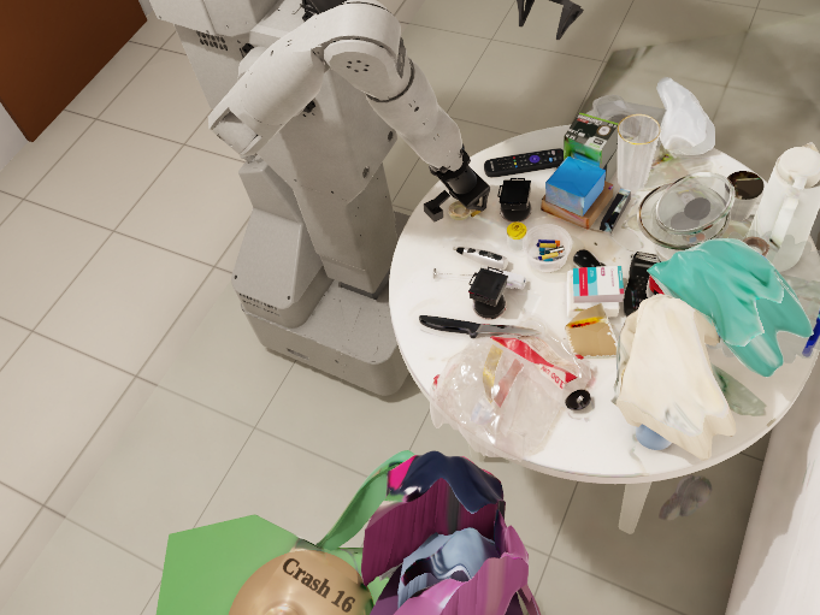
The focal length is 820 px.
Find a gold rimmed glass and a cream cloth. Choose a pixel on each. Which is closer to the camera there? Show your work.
Gold rimmed glass: at (635, 149), depth ≈ 168.4 cm
Cream cloth: at (688, 398), depth ≈ 135.6 cm
Comparison: 135.6 < 168.4
Answer: cream cloth
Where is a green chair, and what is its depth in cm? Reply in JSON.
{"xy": [195, 567], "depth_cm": 176.7}
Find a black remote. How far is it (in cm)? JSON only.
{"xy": [502, 165], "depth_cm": 188.2}
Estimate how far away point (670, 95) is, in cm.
182.2
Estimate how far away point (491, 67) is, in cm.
317.2
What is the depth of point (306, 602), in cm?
167.1
